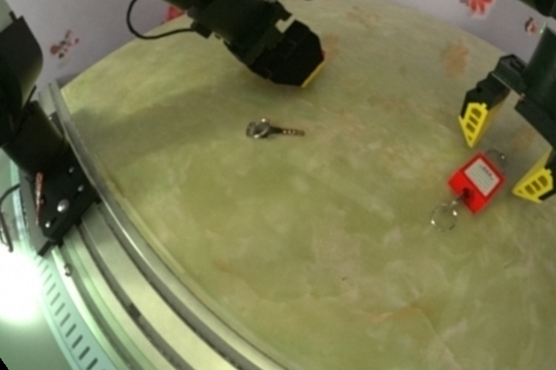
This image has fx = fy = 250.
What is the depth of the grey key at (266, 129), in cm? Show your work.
Actual size ~ 4.6 cm
Endpoints: (246, 129), (297, 129)
Size in the image = 297 - 246 = 51 px
Distance from the camera = focal length * actual size / size in the image = 250 * 4.6 / 51 = 22.5 cm
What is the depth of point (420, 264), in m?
0.15
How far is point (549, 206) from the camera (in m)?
0.17
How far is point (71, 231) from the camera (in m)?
0.15
